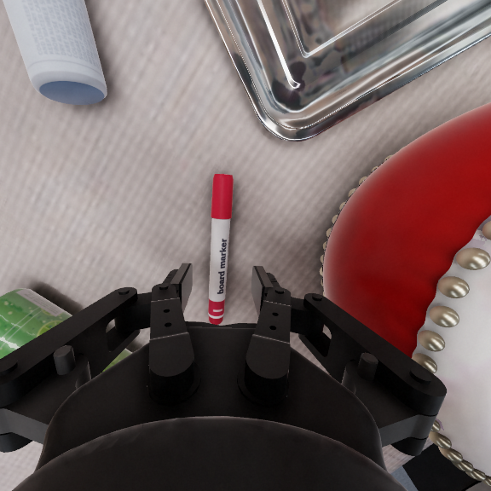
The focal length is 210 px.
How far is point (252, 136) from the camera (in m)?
0.175
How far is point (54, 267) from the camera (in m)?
0.202
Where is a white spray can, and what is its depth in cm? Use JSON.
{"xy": [56, 39], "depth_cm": 12.1}
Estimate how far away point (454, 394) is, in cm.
9.3
